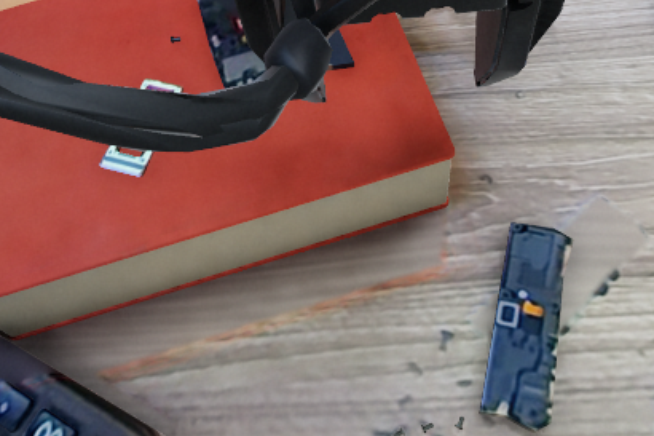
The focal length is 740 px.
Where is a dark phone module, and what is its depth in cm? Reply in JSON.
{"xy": [533, 275], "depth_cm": 24.3}
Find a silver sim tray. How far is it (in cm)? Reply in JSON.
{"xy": [131, 165], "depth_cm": 23.9}
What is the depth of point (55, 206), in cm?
23.6
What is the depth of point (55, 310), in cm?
24.6
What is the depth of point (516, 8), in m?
0.166
